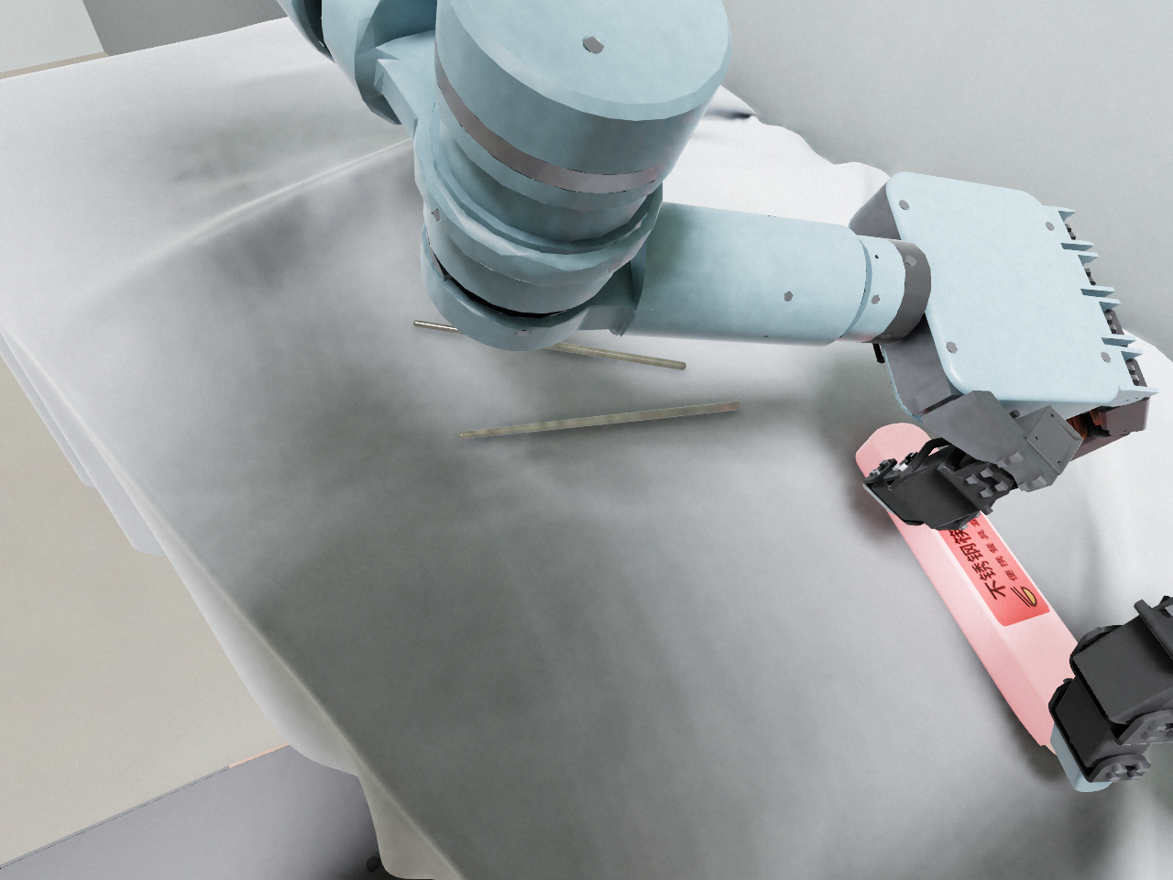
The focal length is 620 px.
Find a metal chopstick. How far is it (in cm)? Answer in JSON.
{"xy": [522, 429], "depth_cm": 36.3}
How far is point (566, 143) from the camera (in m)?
0.125
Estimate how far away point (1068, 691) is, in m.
0.247
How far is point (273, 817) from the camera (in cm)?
61.7
